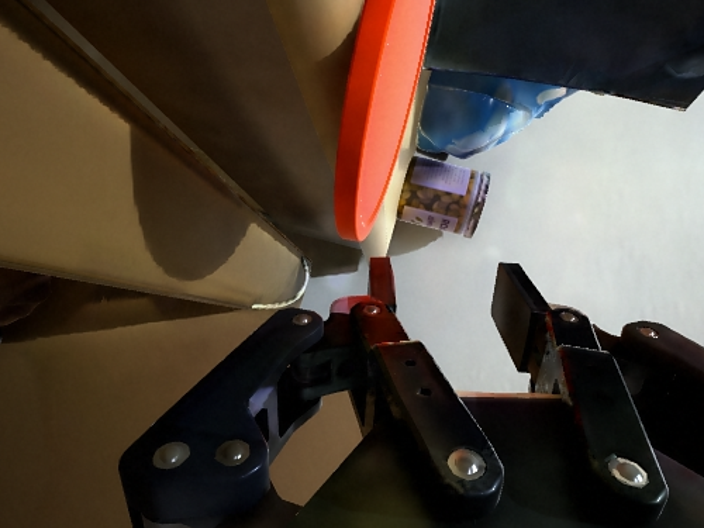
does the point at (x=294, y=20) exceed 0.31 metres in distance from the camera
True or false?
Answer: false
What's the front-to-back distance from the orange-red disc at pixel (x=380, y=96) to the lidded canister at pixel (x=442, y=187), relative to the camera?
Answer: approximately 0.384 metres
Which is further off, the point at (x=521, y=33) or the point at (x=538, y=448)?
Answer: the point at (x=521, y=33)
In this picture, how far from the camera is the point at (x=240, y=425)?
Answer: approximately 0.085 metres
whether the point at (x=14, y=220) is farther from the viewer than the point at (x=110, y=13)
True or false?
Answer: false
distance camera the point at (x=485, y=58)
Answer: approximately 0.393 metres
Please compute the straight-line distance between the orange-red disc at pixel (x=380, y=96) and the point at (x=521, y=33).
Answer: approximately 0.257 metres
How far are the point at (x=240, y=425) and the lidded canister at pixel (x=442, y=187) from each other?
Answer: approximately 0.512 metres
